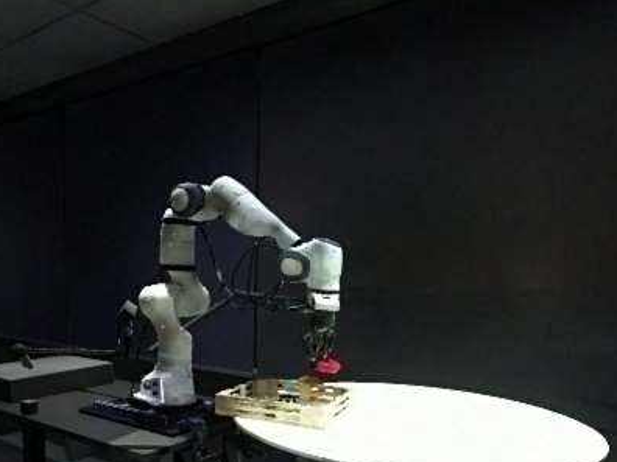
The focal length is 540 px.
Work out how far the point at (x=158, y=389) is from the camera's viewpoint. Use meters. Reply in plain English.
Its depth is about 1.63m.
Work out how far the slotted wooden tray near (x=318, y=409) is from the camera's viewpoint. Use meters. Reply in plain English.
Its depth is about 1.26m.
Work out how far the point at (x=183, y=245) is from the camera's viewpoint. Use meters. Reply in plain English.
Its depth is about 1.67m.
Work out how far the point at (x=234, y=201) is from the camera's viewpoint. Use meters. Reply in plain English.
Its depth is about 1.57m.
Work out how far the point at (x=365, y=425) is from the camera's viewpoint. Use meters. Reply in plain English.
Its depth is about 1.32m.
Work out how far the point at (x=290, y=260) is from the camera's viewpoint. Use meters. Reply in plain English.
Its depth is about 1.48m.
